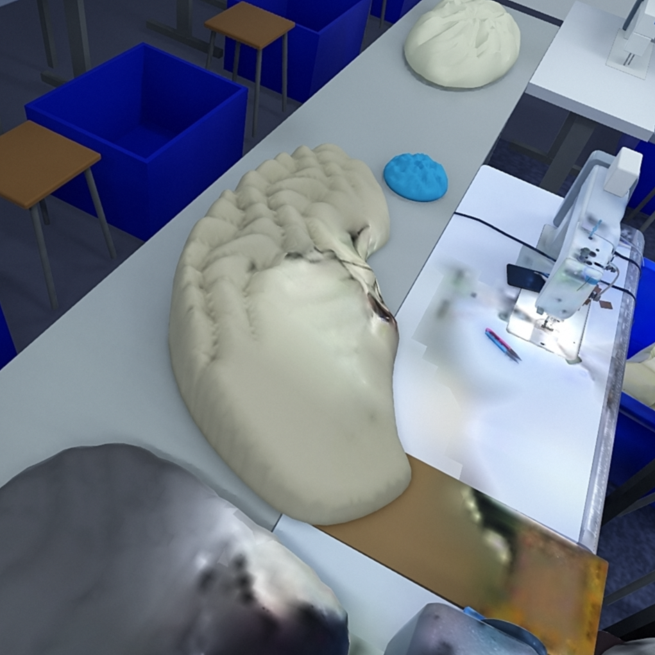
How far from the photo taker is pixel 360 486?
103.5 cm

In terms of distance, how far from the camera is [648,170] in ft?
10.181

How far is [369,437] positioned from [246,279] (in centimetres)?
37.7

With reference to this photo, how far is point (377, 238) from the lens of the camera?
4.883 feet

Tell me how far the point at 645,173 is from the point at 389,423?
268.8 centimetres

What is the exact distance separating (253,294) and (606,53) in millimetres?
2305

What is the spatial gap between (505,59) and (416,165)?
867 millimetres

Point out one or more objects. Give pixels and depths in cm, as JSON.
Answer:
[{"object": "sewing machine", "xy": [606, 178], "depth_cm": 149.1}, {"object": "dark mobile phone", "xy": [519, 277], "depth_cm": 153.9}]

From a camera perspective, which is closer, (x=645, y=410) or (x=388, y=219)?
(x=388, y=219)

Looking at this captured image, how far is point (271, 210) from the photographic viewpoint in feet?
4.291

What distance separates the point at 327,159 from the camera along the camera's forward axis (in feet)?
5.056

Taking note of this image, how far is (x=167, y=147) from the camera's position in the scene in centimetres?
221.5

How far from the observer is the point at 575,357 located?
1402 mm

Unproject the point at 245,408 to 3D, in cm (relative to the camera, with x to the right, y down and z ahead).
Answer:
(-13.8, 13.7, 101.1)

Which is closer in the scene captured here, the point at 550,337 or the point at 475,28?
the point at 550,337

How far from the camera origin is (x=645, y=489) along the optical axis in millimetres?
1732

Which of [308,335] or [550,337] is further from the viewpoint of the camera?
[550,337]

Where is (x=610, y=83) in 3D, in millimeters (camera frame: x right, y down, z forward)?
(1138, -981, 2426)
